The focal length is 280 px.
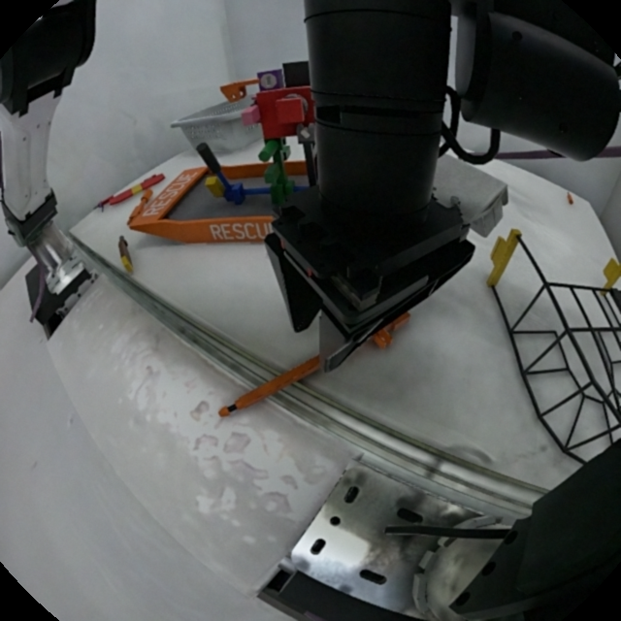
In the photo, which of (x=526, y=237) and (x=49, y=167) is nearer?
(x=526, y=237)

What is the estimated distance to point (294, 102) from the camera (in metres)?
0.220

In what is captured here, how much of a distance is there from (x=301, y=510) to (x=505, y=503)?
0.172 metres

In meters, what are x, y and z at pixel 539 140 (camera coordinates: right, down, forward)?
(0.091, -0.067, 0.066)

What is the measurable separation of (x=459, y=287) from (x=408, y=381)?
127mm

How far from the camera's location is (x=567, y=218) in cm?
35.1

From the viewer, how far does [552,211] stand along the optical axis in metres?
0.366

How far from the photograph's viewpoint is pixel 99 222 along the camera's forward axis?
453 millimetres

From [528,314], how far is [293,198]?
0.269 meters

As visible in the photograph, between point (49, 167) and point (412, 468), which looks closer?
point (412, 468)

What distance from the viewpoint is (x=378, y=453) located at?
19.6 cm

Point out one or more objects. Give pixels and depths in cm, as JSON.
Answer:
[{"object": "green support", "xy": [275, 174], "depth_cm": 29.9}, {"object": "cage", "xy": [504, 249], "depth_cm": 22.1}, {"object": "control stick", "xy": [212, 164], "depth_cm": 29.8}, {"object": "orange rod", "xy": [272, 384], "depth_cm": 20.3}, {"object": "engine", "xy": [295, 94], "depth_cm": 23.2}, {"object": "rudder", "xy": [111, 200], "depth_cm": 49.5}]

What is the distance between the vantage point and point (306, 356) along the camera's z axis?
0.229 m

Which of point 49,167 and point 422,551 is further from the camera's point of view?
point 49,167

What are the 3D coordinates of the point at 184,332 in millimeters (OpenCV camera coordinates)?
(-141, 24, 286)

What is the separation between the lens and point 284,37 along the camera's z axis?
1.861 feet

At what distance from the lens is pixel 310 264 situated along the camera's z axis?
0.117 m

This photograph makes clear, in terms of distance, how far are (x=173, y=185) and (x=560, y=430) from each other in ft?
1.975
